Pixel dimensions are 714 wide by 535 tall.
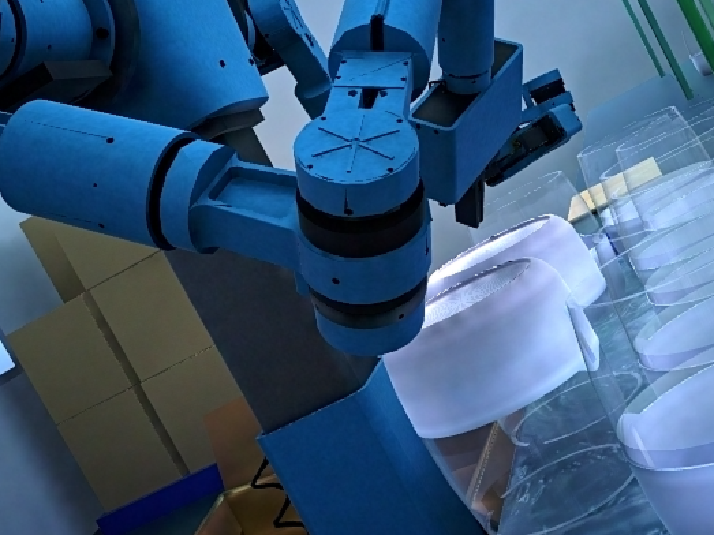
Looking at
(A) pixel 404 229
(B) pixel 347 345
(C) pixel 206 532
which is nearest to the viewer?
(A) pixel 404 229

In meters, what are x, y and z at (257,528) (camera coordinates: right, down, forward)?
(-0.204, 0.534, 2.172)

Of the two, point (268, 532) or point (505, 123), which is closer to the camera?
point (505, 123)

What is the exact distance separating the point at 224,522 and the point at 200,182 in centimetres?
157.2

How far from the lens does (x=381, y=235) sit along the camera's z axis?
0.622 meters

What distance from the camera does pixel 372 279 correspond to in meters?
0.639

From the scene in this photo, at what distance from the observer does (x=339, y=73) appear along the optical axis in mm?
673

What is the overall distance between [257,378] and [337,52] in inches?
20.70

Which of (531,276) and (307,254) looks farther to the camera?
(531,276)

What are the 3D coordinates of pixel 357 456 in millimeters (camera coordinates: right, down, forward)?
(0, 200, 1126)

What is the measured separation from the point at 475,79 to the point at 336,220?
329 mm

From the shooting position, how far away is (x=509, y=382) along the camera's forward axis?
30.18 inches

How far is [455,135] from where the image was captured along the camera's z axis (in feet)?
2.918

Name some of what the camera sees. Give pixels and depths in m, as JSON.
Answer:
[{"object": "rounded container", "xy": [673, 341], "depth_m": 0.558}]

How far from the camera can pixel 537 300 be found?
78.0 centimetres

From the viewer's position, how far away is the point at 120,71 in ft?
3.220

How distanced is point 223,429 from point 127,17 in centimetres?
143.1

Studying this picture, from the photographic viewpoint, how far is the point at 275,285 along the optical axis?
111.5 centimetres
